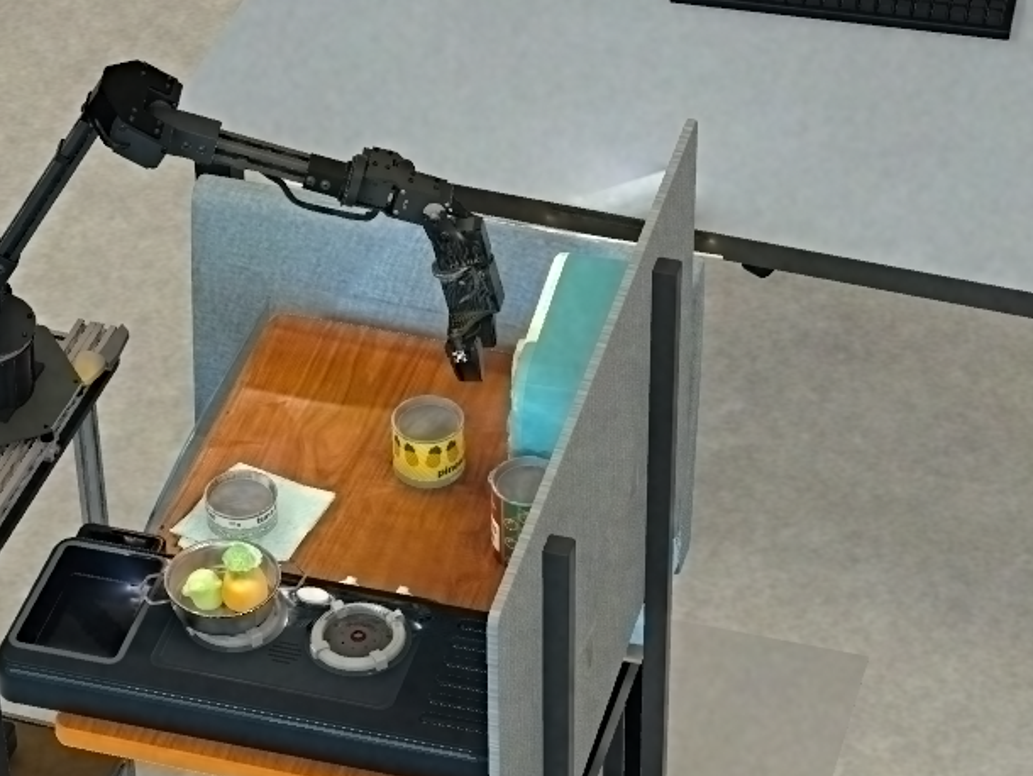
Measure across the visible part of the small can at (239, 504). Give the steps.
Actual size ≈ 6.5 cm
Edge pixels: (204, 504), (277, 504)
Size in pixels = 277 - 204 = 73 px
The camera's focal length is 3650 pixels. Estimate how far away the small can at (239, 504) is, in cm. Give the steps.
Depth = focal length × actual size / size in pixels = 3650 × 6.5 / 73 = 325.0 cm
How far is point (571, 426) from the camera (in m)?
2.911
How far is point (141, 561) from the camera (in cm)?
320.0
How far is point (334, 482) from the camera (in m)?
3.338
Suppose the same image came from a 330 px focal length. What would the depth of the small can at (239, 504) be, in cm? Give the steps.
Depth = focal length × actual size / size in pixels = 330 × 6.5 / 73 = 29.4 cm
